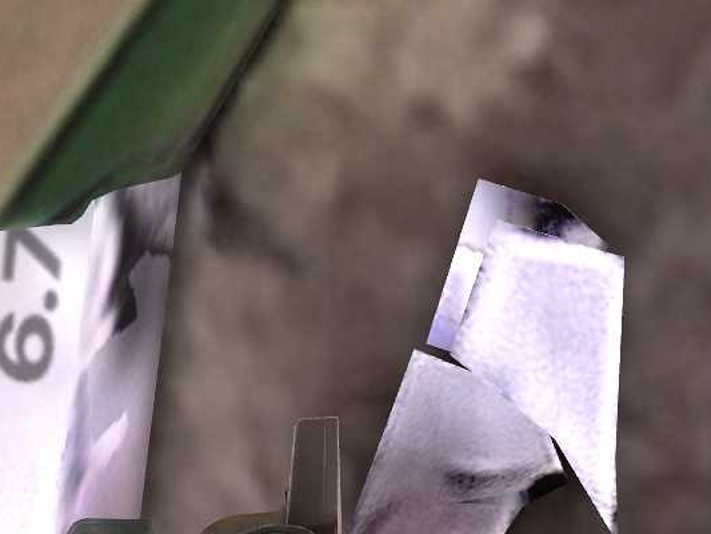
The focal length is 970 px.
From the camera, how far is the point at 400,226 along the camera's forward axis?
191 millimetres

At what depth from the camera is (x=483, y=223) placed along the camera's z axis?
167 mm

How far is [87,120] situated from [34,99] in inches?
0.74

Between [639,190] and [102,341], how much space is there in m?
0.101

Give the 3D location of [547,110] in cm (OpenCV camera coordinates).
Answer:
(3.6, -2.9, 18.2)

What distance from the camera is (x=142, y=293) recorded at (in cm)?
19.0

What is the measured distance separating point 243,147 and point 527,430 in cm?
8.1

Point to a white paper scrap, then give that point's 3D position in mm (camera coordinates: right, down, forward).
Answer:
[514,286], at (22, 3, 138)

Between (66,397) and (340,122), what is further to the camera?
(340,122)

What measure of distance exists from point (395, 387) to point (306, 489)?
0.206ft

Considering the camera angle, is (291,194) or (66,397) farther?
(291,194)

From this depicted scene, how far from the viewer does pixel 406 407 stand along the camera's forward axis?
0.156m

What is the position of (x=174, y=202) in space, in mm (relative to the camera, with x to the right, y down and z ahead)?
(-37, -13, 201)

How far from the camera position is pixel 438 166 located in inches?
7.41

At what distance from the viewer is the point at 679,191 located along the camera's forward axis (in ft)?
0.580

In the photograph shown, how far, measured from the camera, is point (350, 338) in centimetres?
19.5

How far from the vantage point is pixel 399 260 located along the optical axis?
0.192 metres

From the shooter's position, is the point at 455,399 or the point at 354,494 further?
the point at 354,494
